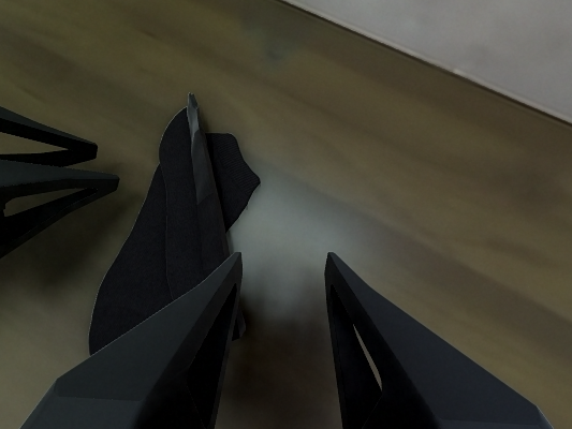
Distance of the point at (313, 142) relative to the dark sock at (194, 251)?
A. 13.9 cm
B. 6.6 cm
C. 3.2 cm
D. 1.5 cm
A
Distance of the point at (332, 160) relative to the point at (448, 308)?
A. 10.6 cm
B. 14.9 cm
B
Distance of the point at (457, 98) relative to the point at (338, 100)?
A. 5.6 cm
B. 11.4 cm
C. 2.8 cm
B
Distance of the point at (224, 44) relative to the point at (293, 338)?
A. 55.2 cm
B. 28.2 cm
B
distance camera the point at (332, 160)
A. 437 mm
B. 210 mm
B
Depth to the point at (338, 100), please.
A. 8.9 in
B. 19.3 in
A
